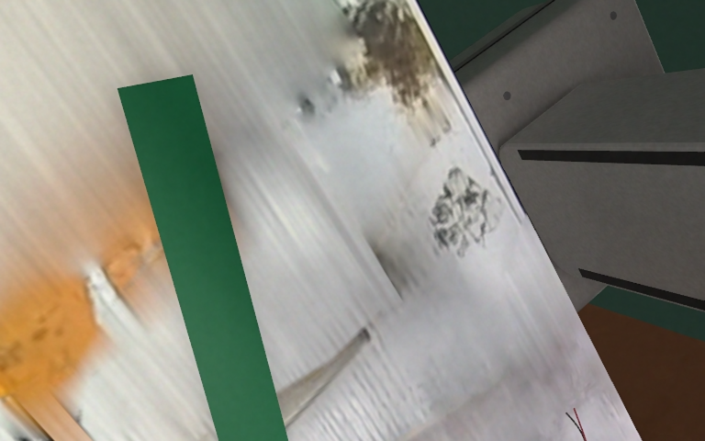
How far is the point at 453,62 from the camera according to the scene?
0.991 meters

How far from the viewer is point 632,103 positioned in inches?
27.60

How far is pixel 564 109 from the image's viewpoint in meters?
0.801

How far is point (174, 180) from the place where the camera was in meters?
0.262

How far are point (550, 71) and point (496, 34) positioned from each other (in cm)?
17.3

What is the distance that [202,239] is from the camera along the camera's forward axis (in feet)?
0.882

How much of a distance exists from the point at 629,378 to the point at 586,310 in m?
0.184

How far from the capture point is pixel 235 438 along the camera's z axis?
28.5 centimetres

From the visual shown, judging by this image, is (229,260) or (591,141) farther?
(591,141)

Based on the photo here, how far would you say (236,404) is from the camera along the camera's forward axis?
28.3 cm

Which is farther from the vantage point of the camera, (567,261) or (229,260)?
(567,261)

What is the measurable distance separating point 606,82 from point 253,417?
0.692 metres

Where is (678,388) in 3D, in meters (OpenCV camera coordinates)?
(0.414, 0.213, 0.787)

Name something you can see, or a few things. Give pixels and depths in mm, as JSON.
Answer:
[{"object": "circuit board strip", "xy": [212, 322], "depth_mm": 275}]

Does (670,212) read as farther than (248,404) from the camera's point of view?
Yes

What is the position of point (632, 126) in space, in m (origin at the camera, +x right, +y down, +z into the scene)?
(0.294, -0.099, 0.649)

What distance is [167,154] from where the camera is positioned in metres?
0.259

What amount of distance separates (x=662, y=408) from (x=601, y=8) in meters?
0.549
